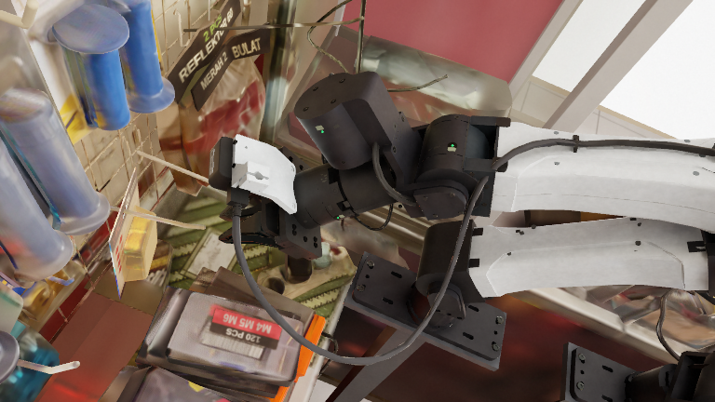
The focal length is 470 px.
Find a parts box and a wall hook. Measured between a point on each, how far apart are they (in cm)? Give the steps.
Parts box: pixel (264, 356), depth: about 44.5 cm
Wall hook: pixel (127, 210), depth: about 46.8 cm
Gap across the image: about 19.8 cm
Depth gap = 46.8 - 44.5 = 2.3 cm
Distance = sqrt(gap across the image^2 + depth gap^2) = sqrt(19.8^2 + 2.3^2) = 19.9 cm
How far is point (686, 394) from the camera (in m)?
0.533
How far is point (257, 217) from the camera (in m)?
0.440
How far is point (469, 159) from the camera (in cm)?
36.4
